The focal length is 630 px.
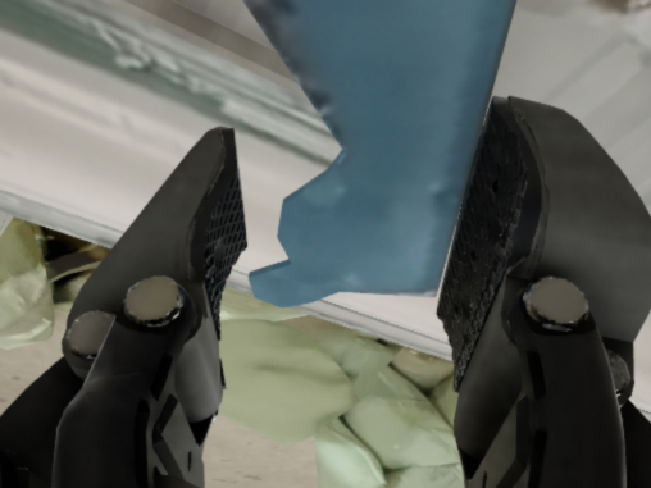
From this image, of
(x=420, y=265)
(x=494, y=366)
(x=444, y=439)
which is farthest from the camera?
(x=444, y=439)

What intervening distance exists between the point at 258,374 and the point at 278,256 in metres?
1.46

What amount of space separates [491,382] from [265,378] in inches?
64.00

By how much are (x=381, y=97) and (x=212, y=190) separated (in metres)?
0.04

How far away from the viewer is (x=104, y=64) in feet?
0.65

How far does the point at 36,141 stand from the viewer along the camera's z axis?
0.705ft

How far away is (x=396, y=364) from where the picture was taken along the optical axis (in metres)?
1.86

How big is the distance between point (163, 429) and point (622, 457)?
51mm

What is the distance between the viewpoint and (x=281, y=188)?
23.3cm

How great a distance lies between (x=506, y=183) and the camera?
3.71 inches

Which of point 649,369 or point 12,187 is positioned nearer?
point 12,187

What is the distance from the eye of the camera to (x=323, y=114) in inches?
4.72

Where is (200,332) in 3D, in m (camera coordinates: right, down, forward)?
(-0.018, 0.013, 0.089)

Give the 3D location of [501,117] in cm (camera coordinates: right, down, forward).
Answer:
(2.6, -1.9, 9.2)

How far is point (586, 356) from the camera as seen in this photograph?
0.236 feet

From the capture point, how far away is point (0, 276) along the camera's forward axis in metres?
1.51

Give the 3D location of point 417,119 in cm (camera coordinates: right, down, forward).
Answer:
(1.7, -2.4, 11.9)

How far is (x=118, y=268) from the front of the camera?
0.321 ft

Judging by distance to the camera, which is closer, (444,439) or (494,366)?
(494,366)

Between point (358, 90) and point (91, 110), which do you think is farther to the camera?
point (91, 110)

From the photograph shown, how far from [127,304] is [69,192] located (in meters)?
0.17

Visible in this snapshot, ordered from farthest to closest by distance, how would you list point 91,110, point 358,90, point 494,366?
1. point 91,110
2. point 358,90
3. point 494,366

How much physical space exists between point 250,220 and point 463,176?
127 millimetres
